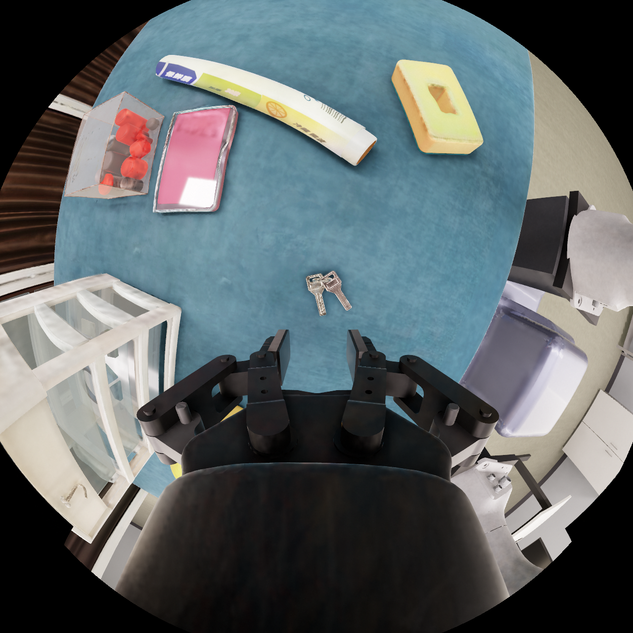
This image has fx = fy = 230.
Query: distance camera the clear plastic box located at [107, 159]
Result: Approximately 125 mm.
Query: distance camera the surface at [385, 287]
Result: Approximately 233 mm.
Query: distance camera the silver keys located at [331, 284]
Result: Approximately 229 mm.
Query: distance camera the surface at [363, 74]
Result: Approximately 159 mm.
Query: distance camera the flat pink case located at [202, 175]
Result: Approximately 190 mm.
